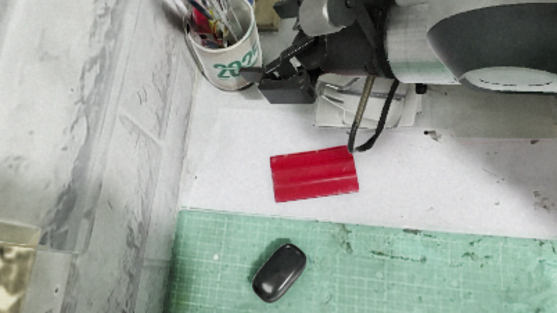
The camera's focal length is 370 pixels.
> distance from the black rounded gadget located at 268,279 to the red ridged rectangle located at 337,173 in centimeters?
About 15.4 centimetres.
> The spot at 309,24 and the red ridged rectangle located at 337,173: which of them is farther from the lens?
The red ridged rectangle located at 337,173.
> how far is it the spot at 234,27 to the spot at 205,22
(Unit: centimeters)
About 4.2 centimetres.
